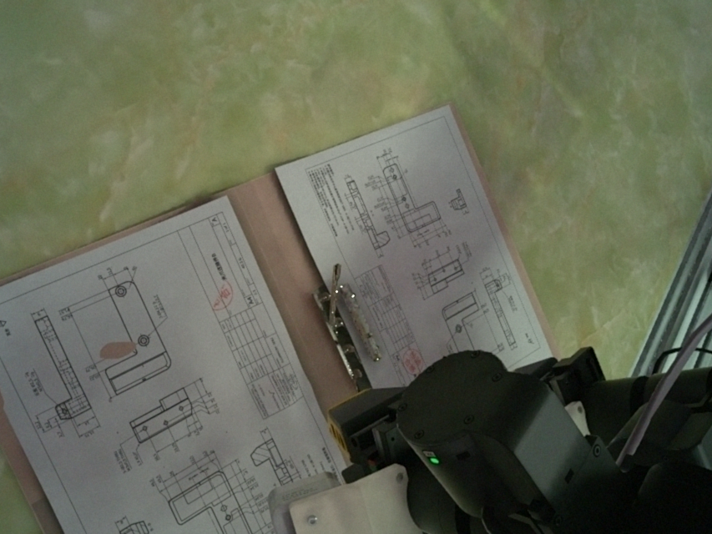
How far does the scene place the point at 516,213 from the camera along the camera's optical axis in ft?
2.578

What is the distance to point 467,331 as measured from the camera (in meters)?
0.727

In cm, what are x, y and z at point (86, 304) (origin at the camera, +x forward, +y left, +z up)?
(55.3, 19.4, -2.7)

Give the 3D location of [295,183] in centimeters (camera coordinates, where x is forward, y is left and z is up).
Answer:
(65.2, 5.1, 7.0)

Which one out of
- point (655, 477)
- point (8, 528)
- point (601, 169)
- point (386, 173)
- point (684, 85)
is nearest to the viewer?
point (655, 477)

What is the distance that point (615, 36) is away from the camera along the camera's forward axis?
0.907 meters

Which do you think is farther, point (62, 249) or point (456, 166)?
point (456, 166)

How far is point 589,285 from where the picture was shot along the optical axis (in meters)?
0.824

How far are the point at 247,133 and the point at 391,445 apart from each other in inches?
12.34

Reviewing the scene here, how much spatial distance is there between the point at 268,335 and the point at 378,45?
0.300 meters

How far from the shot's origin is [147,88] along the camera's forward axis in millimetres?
604

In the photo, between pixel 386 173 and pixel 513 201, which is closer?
pixel 386 173

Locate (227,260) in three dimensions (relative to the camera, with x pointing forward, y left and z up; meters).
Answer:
(0.605, 0.101, 0.005)

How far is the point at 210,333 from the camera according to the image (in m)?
0.597

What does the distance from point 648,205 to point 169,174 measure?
0.560 meters

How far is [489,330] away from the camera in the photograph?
741 mm

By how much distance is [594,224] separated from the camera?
842 mm

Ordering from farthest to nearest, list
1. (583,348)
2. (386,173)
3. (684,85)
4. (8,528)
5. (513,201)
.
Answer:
(684,85) > (513,201) > (386,173) > (583,348) > (8,528)

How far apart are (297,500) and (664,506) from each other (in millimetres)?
187

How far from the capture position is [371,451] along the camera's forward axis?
17.73 inches

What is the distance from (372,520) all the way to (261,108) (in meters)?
0.367

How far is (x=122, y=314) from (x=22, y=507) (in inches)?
5.75

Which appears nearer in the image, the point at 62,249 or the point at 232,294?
the point at 62,249
